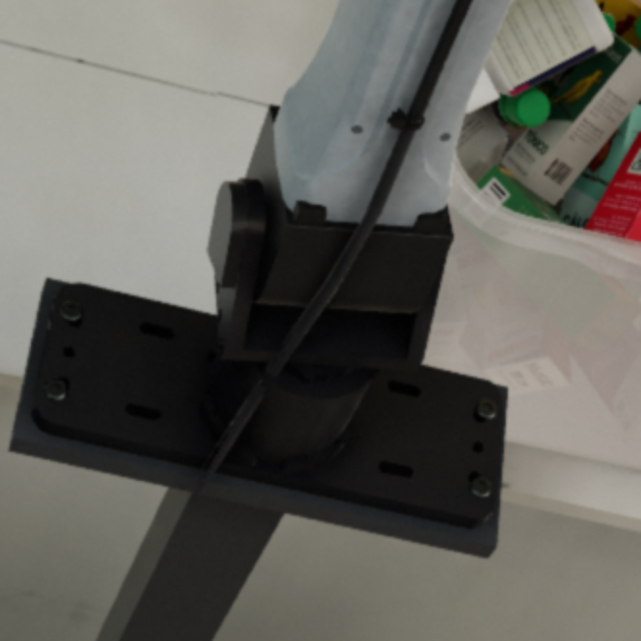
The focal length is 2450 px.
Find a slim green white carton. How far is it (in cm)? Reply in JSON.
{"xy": [574, 105], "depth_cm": 129.2}
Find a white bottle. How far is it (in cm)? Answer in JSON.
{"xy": [535, 53], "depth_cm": 126.0}
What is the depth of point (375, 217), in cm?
91.0
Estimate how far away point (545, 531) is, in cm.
138.5
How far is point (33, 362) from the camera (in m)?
1.028
